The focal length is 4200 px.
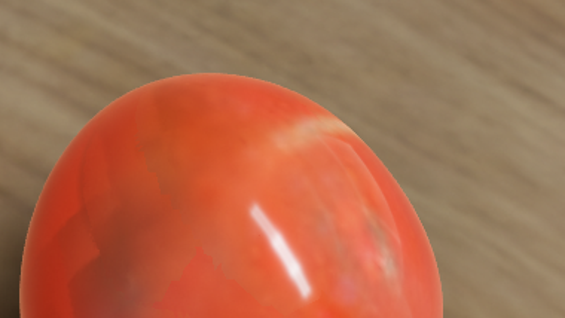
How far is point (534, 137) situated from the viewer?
0.631m

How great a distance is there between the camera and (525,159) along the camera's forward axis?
0.629 m

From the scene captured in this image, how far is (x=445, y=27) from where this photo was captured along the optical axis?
644mm

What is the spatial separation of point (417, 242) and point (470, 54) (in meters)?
0.079

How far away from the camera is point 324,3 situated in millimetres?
647

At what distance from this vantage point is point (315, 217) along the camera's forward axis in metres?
0.554

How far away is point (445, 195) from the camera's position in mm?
625

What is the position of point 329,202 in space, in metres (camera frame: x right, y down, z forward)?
(0.006, 0.006, 0.556)

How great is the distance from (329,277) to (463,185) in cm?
7.7

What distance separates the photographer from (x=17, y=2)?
647 mm

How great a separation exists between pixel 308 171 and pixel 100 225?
2.9 centimetres

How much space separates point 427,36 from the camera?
643 mm

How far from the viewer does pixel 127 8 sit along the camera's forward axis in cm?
64.6

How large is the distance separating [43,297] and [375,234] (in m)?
0.046

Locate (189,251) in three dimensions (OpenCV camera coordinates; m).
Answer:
(-0.012, 0.012, 0.552)

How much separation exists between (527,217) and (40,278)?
8.8 cm

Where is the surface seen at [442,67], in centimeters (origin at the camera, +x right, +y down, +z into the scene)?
(2.4, -1.4, 64.0)

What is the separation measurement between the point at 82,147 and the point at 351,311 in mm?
46
